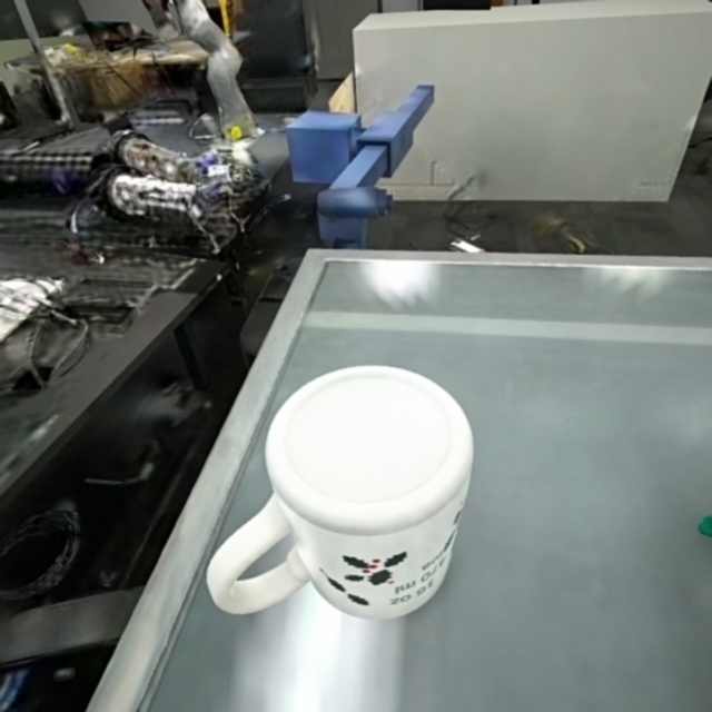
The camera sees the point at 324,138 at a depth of 1624 millimeters.
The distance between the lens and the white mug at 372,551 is 213 millimeters.
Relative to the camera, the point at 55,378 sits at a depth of 1265 millimeters.
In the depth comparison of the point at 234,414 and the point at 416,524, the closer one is the point at 416,524.
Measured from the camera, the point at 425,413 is 245 millimeters away.
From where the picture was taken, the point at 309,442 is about 236 millimeters away.
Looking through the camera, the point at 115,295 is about 1558 millimeters away.
